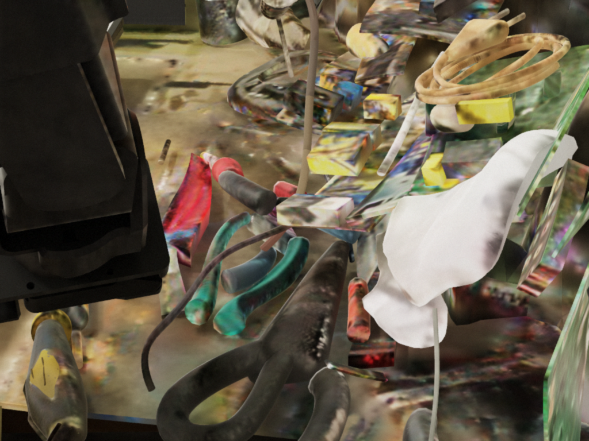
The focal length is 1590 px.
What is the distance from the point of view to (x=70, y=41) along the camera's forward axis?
0.521 metres

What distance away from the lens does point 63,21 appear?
0.507m

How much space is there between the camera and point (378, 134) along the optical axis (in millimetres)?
949

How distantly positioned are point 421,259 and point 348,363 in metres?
0.136

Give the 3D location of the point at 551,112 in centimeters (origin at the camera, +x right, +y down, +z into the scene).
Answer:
(14.4, -6.1, 89.3)

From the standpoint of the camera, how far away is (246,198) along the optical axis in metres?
1.028

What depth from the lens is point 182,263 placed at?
1.034 meters

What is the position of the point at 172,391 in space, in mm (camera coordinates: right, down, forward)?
(-67, 95, 877)

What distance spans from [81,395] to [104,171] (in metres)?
0.260

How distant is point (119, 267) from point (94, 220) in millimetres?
52

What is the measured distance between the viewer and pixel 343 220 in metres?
0.910

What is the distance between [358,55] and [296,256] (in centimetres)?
16.7

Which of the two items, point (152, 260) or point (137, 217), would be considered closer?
point (137, 217)

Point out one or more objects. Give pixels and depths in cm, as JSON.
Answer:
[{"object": "crumpled white cloth", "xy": [436, 230], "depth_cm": 81.8}, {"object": "green handled pliers", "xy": [260, 295], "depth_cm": 98.5}, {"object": "yellow black screwdriver", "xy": [48, 396], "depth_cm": 87.4}, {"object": "coiled tan cord", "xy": [481, 47], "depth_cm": 93.0}]

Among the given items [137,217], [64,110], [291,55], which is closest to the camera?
[64,110]

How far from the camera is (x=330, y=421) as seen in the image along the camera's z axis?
869mm

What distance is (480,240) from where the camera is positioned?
2.580 ft

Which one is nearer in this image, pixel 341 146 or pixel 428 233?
pixel 428 233
